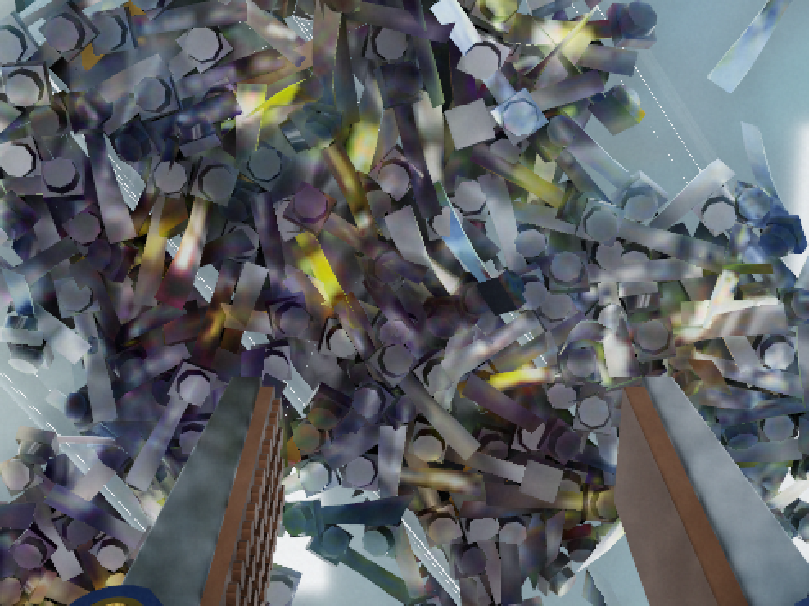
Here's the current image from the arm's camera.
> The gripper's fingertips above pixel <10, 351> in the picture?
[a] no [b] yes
a
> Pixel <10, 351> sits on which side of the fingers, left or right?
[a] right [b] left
b
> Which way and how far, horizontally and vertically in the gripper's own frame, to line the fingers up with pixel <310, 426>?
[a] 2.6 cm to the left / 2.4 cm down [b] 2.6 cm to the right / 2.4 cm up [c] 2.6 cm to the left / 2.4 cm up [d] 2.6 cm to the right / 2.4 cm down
a
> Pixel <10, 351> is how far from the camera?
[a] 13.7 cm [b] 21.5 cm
b
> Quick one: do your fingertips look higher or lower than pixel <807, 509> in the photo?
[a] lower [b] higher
b
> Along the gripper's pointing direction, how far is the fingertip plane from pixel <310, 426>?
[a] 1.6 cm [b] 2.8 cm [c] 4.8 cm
c
